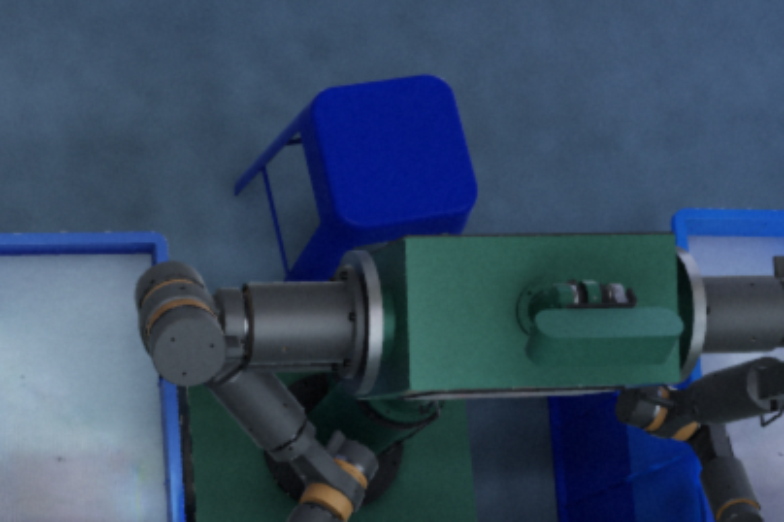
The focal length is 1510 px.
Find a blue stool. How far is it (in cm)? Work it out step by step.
Position in the image: (367, 140)
Opposite edges: (325, 89), (379, 242)
Size in pixels = √((379 - 325)² + (242 - 89)²) = 162 px
True size ≈ 27.2 cm
Depth = focal length × true size / size in pixels = 1510 × 27.2 / 162 = 253.5 cm
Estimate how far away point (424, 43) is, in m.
3.106
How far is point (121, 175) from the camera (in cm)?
295.6
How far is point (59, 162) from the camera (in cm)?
294.4
